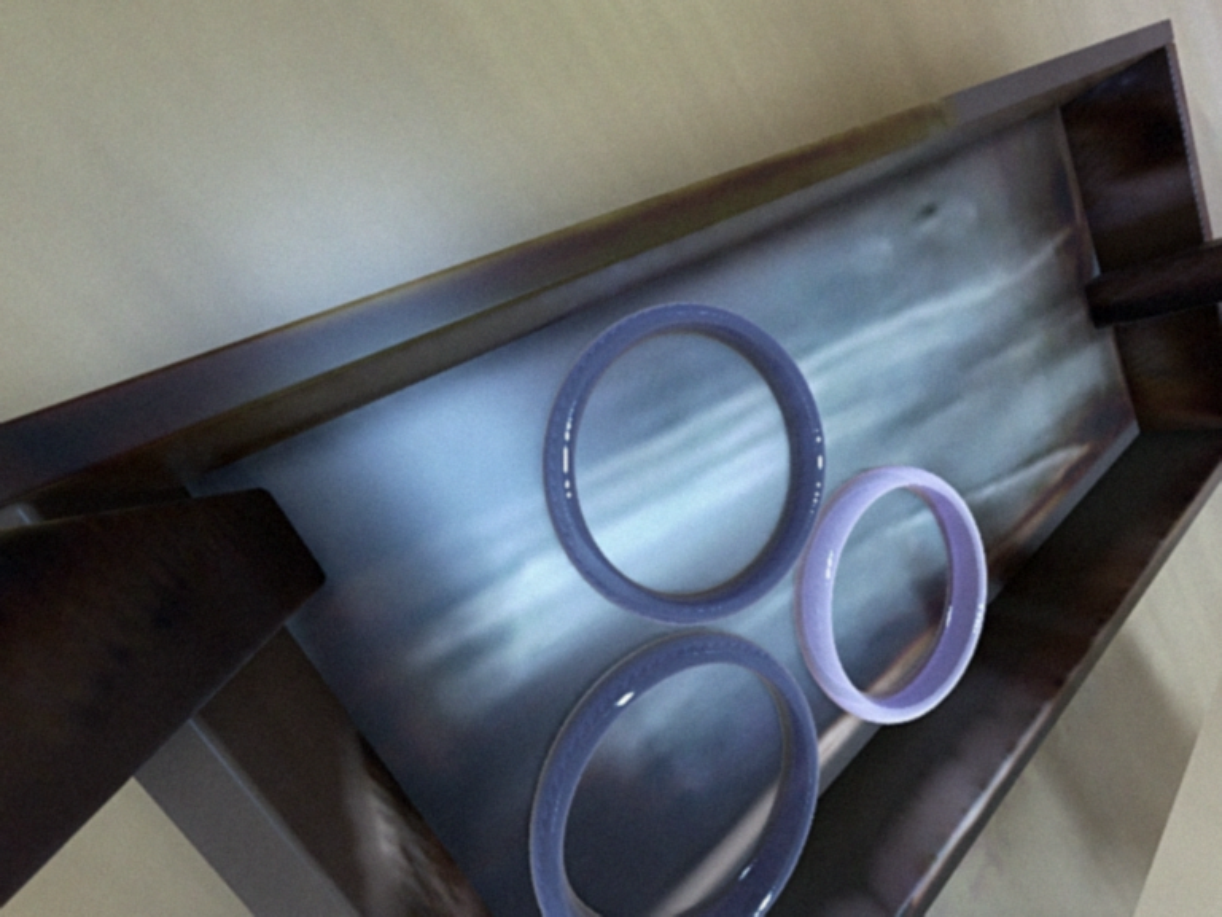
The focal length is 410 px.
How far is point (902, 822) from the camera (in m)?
0.095
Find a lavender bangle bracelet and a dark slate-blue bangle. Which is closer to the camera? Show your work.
Lavender bangle bracelet: pixel (890, 707), depth: about 10.6 cm
Dark slate-blue bangle: pixel (642, 322), depth: about 7.9 cm
Comparison: 7.9 < 10.6
Closer: dark slate-blue bangle
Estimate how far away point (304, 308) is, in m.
0.073
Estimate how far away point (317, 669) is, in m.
0.067
